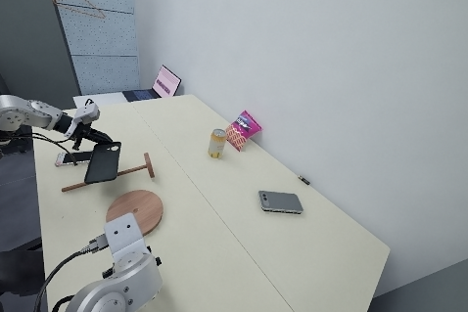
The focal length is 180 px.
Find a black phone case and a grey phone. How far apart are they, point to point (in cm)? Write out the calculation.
Black phone case: pixel (96, 168), depth ≈ 50.0 cm
Grey phone: pixel (264, 198), depth ≈ 62.9 cm
Difference in the image plane ≈ 50.4 cm
Depth difference = 62.9 - 50.0 = 12.9 cm
Straight-line distance = sqrt(difference in the image plane^2 + depth difference^2) = sqrt(50.4^2 + 12.9^2) = 52.0 cm
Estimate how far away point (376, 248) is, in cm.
57.6
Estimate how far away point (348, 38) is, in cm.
53.4
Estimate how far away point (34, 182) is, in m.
1.376
